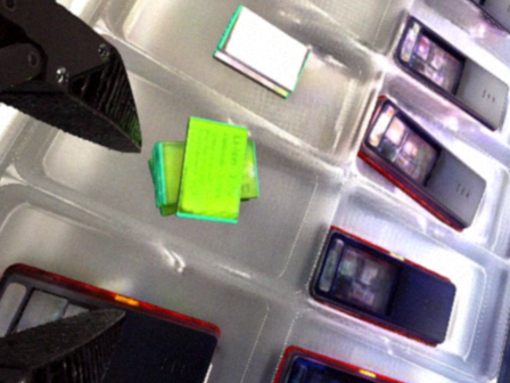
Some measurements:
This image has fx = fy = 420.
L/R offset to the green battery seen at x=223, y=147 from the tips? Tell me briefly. Maybe 0.031m to the right.
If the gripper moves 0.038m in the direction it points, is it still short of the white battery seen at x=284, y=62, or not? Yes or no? Yes.
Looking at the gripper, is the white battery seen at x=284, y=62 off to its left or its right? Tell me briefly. Going by the photo, right.
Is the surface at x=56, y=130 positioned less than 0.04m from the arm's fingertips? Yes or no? No.
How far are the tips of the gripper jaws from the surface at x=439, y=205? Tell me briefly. Something like 0.226m.
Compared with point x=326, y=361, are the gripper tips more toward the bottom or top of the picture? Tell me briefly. The gripper tips are nearer the top of the picture than point x=326, y=361.
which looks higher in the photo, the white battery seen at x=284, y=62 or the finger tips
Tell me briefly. The white battery seen at x=284, y=62 is higher in the photo.
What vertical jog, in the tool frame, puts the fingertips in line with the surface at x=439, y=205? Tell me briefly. It's 0.021m up in the gripper's frame.
